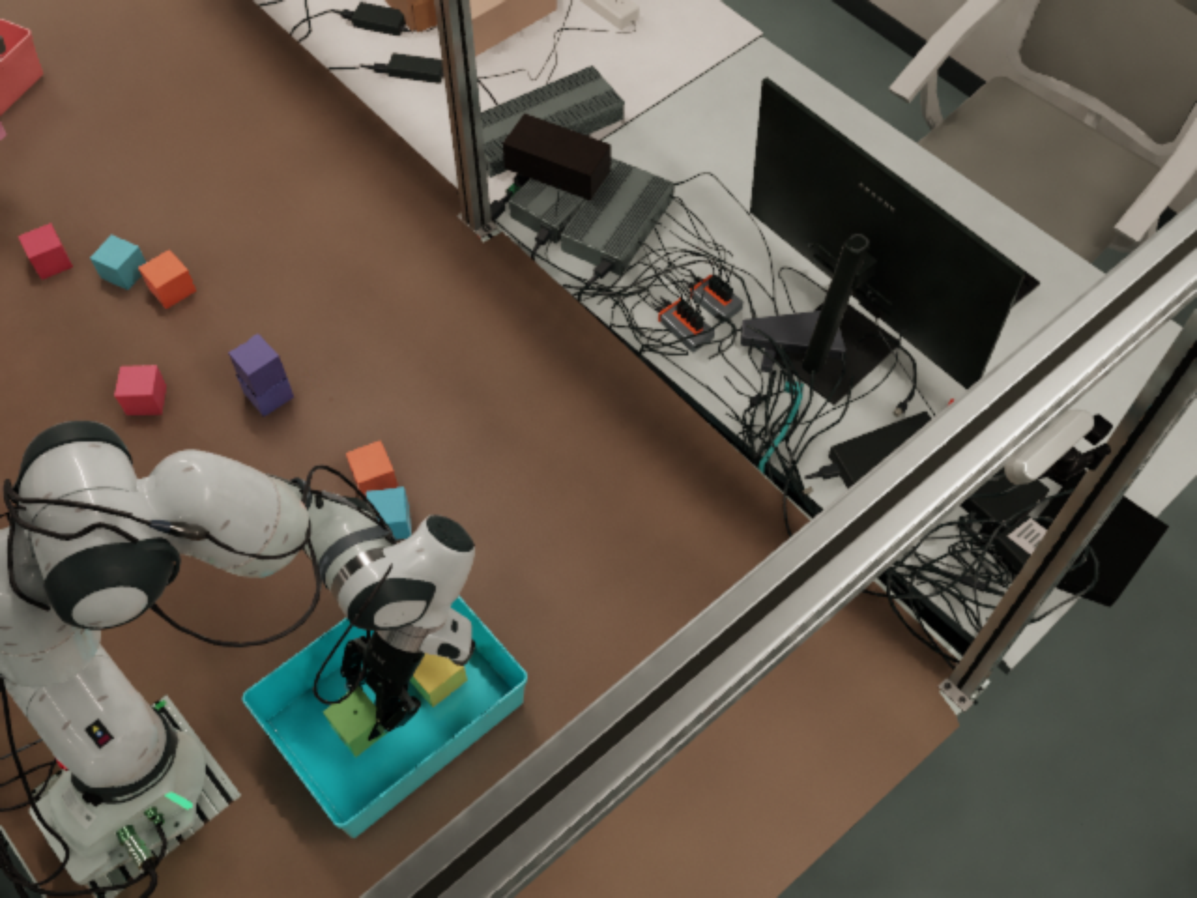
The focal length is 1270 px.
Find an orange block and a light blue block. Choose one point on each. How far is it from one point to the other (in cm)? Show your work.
Orange block: pixel (163, 272), depth ≈ 219.1 cm
Light blue block: pixel (124, 255), depth ≈ 221.1 cm
Gap across the image ≈ 8.2 cm
Depth gap = 221.1 - 219.1 = 2.0 cm
Straight-line distance = √(gap across the image² + depth gap²) = √(8.2² + 2.0²) = 8.4 cm
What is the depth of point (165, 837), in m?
1.68
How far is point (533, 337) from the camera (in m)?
2.20
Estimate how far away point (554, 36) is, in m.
2.60
